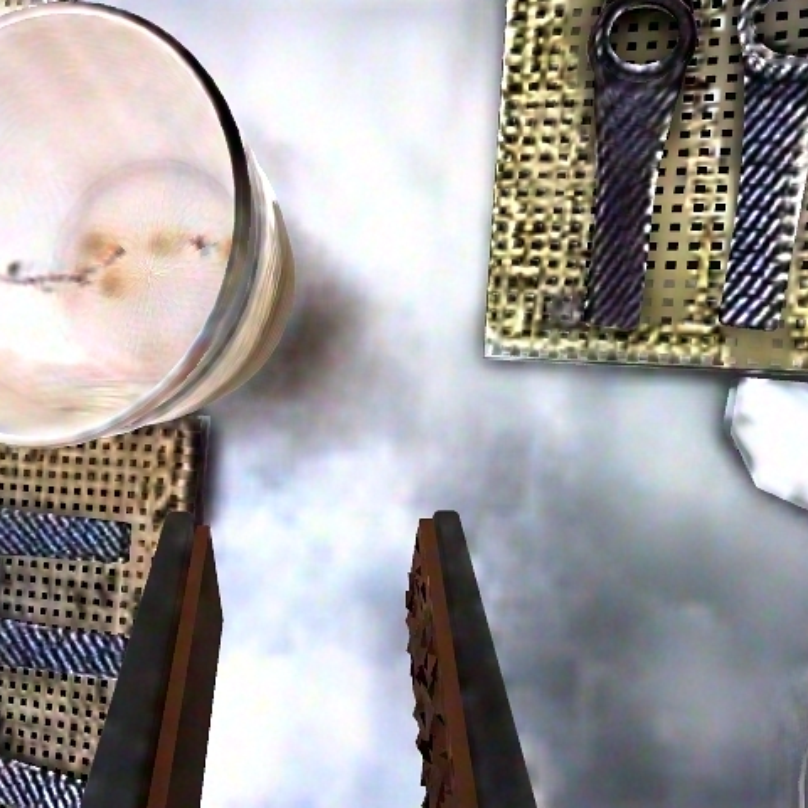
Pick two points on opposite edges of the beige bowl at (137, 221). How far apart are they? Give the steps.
True size ≈ 14.6 cm
Edge pixels: (11, 11), (97, 439)
Apparent size = √((97 − 11)² + (439 − 11)²) = 437 px
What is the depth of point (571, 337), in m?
0.288
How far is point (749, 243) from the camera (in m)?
0.266
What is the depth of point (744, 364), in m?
0.268
